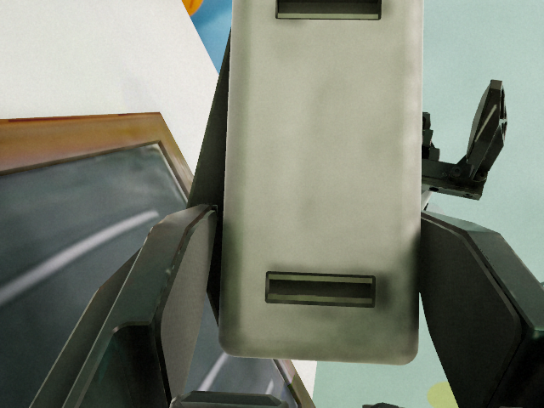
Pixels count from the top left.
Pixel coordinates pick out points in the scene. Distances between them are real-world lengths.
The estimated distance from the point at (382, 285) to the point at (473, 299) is 2.3 centimetres.
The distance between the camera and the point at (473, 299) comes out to 7.3 centimetres.
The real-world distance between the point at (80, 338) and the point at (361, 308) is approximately 6.0 centimetres.
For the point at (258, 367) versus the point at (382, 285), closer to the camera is the point at (382, 285).
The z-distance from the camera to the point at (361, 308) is 9.3 centimetres.
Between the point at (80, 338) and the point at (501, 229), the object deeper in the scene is the point at (501, 229).
